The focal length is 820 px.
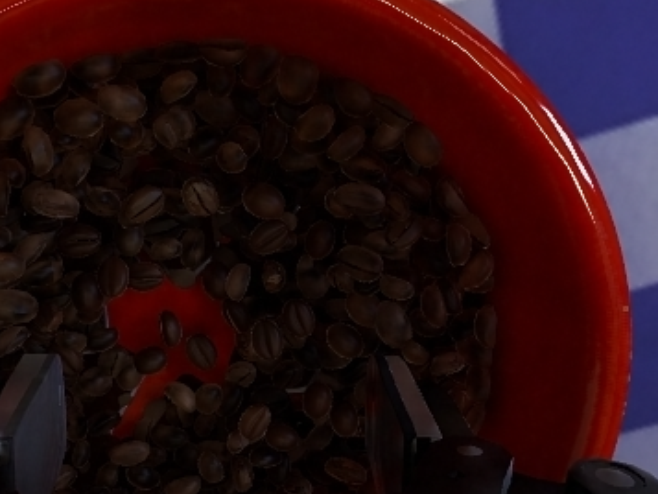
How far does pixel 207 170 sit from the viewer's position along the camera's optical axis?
19.0 cm

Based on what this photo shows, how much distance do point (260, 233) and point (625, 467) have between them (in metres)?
0.089

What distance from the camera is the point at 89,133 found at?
0.536 feet

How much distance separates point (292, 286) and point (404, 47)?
71 millimetres

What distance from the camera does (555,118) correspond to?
14.7 cm

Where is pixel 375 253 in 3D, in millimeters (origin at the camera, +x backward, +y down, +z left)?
(-182, 1, -10)

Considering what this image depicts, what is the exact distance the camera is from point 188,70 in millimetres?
166

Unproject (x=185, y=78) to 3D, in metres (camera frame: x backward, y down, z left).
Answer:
(-0.164, -0.034, 0.029)

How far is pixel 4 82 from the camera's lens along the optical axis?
155 millimetres

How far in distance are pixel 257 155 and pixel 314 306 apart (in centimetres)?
4.0

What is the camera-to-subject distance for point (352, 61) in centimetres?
16.4

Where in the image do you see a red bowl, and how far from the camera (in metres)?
[561,220], 0.155 metres

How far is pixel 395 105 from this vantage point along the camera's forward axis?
0.562ft

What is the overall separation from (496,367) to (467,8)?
8.2 centimetres

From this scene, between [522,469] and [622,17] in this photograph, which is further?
[622,17]

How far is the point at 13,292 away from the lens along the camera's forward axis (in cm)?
16.9
